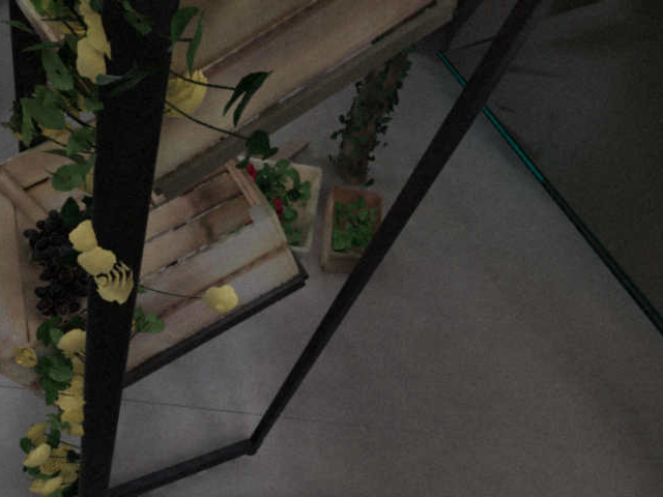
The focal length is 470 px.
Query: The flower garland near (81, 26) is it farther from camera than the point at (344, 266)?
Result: nope
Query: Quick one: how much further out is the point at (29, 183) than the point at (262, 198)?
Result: Close to 21.0 centimeters.
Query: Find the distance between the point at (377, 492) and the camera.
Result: It's 113.6 centimeters away.
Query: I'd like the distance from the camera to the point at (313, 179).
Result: About 197.4 centimeters.
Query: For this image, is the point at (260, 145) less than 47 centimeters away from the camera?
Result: yep
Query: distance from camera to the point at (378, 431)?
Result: Maybe 126.5 centimeters.
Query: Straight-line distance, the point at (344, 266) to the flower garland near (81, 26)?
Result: Just about 136.9 centimeters.
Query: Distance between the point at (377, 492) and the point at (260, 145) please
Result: Approximately 107.6 centimeters.
